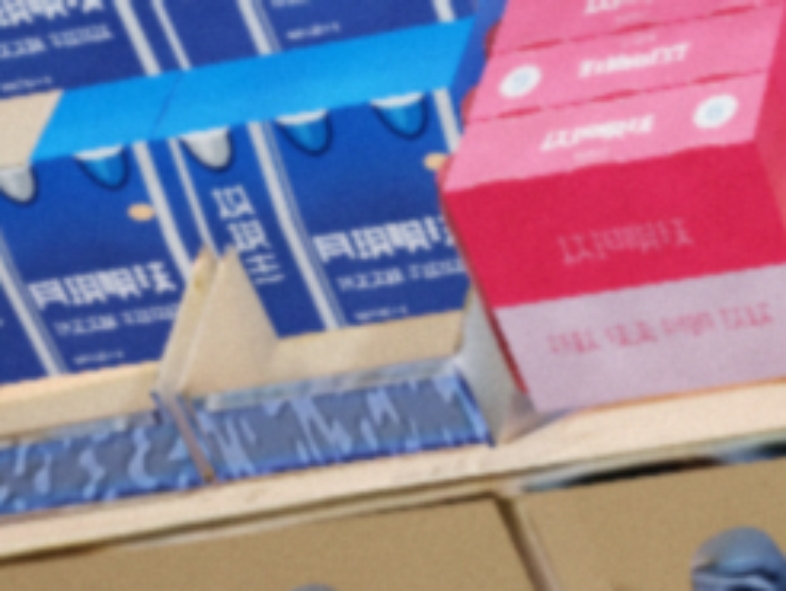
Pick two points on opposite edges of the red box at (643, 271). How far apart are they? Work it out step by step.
Actual size ≈ 17.7 cm
Edge pixels: (613, 99), (664, 392)
Size in pixels = sqrt((664 - 613)^2 + (392 - 99)^2) = 297 px
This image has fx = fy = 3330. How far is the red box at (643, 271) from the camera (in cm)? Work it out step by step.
Depth = focal length * actual size / size in pixels = 3330 * 17.7 / 297 = 198.5 cm
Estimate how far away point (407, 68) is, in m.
2.009
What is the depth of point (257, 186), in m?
2.049
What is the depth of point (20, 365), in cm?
217.5
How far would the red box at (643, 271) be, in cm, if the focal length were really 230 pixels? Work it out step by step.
Depth = focal length * actual size / size in pixels = 230 * 17.7 / 297 = 13.7 cm
